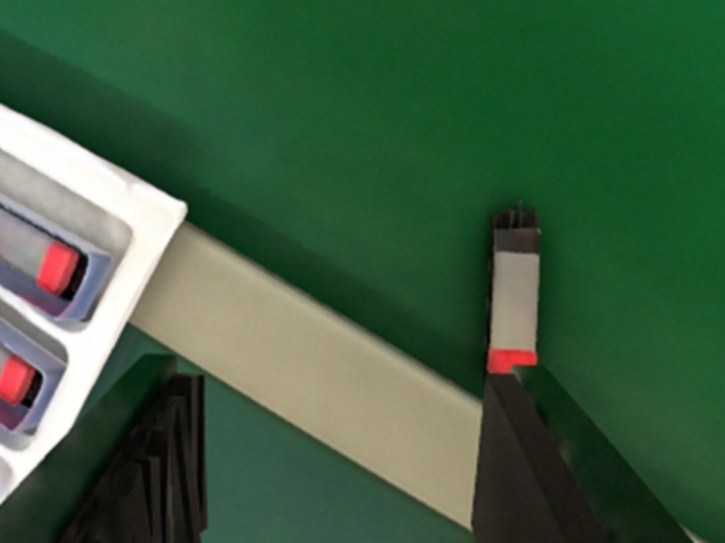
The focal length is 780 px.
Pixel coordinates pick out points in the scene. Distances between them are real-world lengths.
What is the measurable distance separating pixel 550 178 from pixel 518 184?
0.043 feet

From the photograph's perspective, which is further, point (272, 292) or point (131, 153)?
point (131, 153)

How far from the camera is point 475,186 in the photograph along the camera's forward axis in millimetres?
303

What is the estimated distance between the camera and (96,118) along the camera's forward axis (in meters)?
0.308

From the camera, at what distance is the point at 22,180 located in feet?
0.916

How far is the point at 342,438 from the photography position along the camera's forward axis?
10.76 inches

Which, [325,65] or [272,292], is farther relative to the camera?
[325,65]

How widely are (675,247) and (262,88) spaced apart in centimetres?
17.7

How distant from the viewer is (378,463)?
0.894 feet

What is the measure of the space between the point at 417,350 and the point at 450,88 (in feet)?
0.344

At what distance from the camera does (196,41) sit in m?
0.309

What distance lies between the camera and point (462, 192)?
303 mm

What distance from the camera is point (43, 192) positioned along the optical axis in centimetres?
27.9

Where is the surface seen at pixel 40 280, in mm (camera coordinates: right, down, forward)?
(-114, 1, 261)

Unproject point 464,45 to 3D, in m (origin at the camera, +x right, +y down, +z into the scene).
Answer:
(0.041, -0.092, 0.306)

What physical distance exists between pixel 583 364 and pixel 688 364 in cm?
4.6
